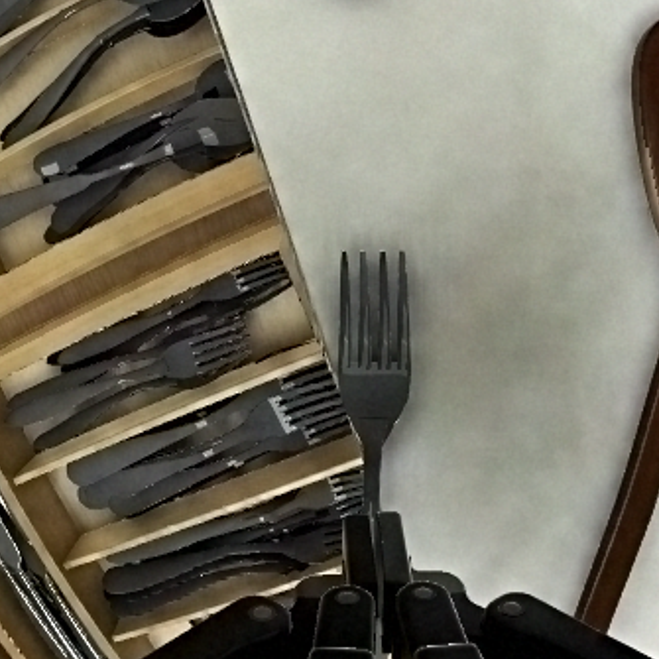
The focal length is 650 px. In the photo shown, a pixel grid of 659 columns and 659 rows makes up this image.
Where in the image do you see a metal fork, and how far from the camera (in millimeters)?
[364,386], 200 millimeters

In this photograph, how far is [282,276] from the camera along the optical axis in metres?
0.382

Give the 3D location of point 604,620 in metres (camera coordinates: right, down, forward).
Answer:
(0.107, 0.109, 0.215)

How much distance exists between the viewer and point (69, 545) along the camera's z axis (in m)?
0.407

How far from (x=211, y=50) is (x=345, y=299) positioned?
0.217 meters

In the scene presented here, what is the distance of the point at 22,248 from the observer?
38.8cm

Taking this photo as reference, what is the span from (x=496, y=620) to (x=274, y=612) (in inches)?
1.82

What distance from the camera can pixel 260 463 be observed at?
0.419 metres

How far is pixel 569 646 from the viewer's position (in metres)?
0.109

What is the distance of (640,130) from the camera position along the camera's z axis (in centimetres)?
18.1

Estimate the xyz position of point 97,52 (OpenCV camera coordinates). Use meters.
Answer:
(-0.133, -0.165, 0.338)

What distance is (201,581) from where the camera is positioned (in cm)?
40.3

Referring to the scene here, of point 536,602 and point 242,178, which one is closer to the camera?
point 536,602

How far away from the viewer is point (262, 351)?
404mm

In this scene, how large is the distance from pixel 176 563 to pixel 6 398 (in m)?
0.166

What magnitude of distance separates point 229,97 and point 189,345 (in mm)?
150
